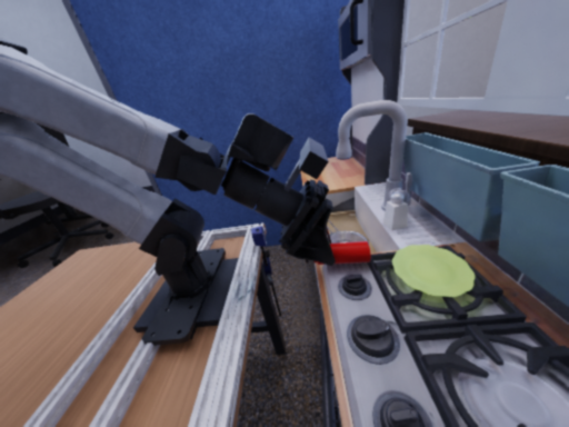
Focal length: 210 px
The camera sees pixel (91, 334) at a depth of 35 cm.
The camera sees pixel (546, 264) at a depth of 23 cm.
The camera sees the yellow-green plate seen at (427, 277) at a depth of 30 cm.
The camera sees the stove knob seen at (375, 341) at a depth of 24 cm.
